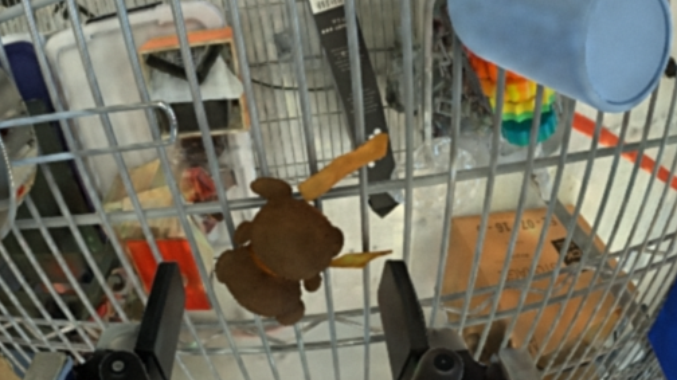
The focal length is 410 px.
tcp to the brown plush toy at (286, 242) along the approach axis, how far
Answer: 1.2 centimetres
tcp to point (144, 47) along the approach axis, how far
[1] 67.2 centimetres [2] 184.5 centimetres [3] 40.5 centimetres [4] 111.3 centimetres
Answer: 3
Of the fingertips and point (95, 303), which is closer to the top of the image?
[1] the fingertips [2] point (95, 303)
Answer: 1
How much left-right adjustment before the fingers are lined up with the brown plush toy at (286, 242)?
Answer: Right: 0.2 centimetres
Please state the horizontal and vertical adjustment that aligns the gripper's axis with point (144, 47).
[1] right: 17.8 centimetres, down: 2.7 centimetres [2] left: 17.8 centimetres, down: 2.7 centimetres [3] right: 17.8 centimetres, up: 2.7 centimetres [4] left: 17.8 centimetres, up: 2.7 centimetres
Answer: 2
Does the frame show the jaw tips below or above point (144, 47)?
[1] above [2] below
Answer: 2
